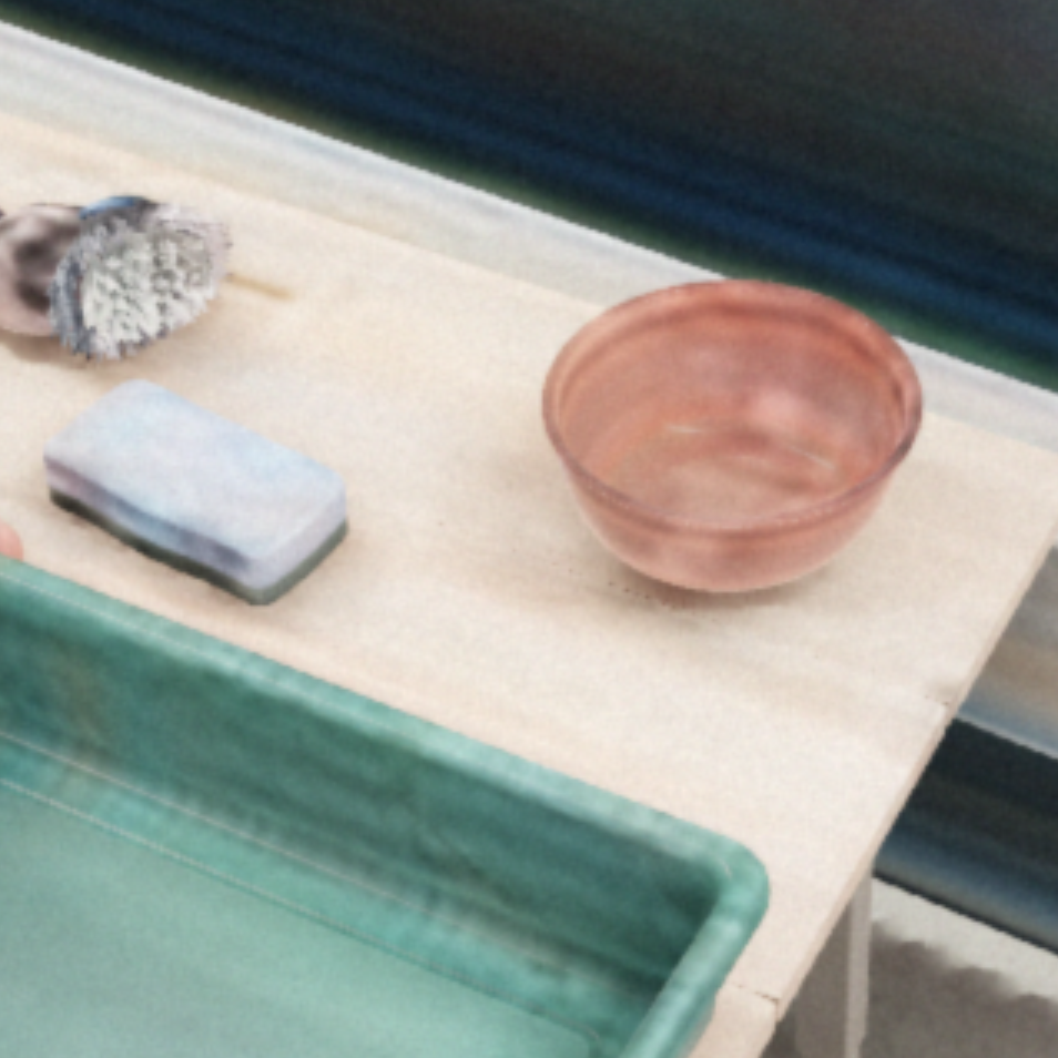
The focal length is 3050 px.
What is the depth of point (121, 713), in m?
1.06
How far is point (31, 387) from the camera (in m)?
1.24
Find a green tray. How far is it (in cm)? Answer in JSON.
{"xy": [207, 996], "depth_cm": 100.1}
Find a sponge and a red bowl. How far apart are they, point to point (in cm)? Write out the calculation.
Sponge: pixel (164, 484), depth ≈ 115.2 cm
Red bowl: pixel (657, 450), depth ≈ 119.4 cm
Gap in the image plane ≈ 18.7 cm
Depth gap = 119.4 − 115.2 = 4.2 cm
Distance = √(gap in the image plane² + depth gap²) = √(18.7² + 4.2²) = 19.2 cm
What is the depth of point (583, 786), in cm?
97.6
